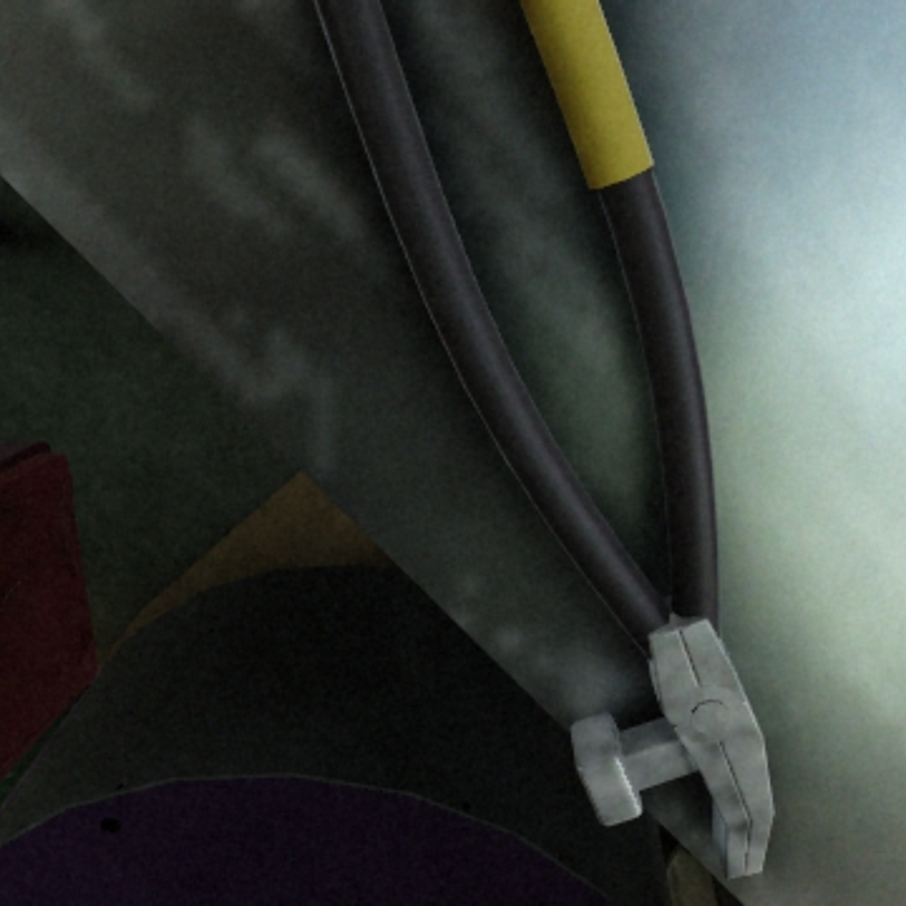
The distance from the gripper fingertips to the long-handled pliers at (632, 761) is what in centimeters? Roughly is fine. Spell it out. Thirteen centimetres
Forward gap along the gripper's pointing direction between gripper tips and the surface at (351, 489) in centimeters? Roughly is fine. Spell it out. Ten centimetres
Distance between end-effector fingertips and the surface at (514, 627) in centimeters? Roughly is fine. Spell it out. Twelve centimetres
